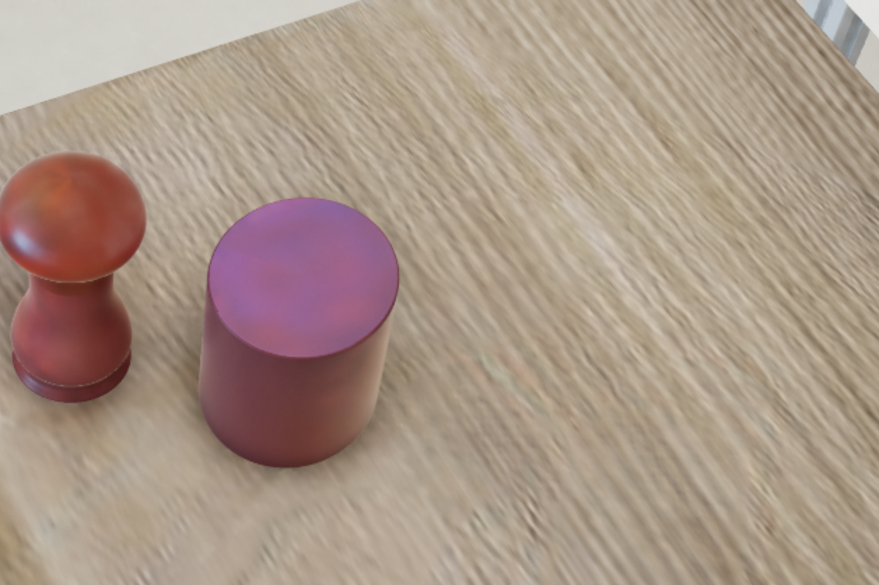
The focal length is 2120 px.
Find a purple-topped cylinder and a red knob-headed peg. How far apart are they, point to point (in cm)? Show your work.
Purple-topped cylinder: at (289, 322), depth ≈ 40.9 cm
Red knob-headed peg: at (53, 233), depth ≈ 39.8 cm
Gap in the image plane ≈ 4.7 cm
Depth gap = 40.9 - 39.8 = 1.1 cm
Distance = sqrt(gap in the image plane^2 + depth gap^2) = sqrt(4.7^2 + 1.1^2) = 4.8 cm
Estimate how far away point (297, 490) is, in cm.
43.3
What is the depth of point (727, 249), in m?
0.484
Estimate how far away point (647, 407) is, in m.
0.454
